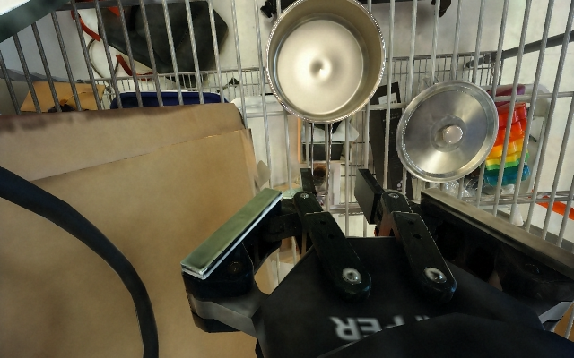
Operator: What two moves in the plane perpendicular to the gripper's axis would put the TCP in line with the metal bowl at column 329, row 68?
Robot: right 0.6 centimetres, up 7.3 centimetres
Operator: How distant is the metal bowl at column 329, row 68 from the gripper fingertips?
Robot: 11.5 centimetres
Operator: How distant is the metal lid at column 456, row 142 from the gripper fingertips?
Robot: 15.2 centimetres
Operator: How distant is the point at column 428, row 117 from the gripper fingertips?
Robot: 13.2 centimetres
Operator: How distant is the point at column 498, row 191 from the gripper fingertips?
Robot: 20.8 centimetres
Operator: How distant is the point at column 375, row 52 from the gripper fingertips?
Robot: 12.0 centimetres
